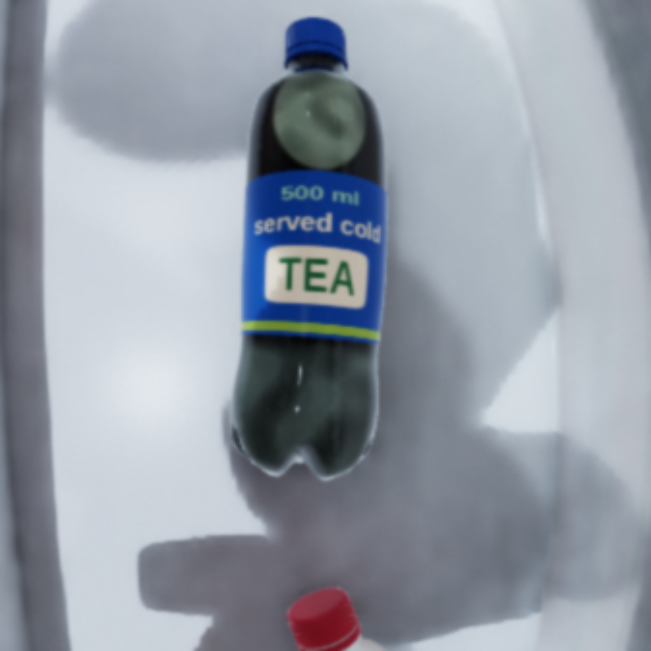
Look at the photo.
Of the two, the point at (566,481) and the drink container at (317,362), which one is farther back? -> The point at (566,481), I'd say.
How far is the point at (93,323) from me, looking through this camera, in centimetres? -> Estimated at 25.8 cm.
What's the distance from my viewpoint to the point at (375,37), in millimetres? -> 283 mm.
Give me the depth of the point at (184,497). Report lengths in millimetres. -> About 257 mm from the camera.
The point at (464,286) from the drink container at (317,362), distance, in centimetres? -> Looks like 11.0 cm.
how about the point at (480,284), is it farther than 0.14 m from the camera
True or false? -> True
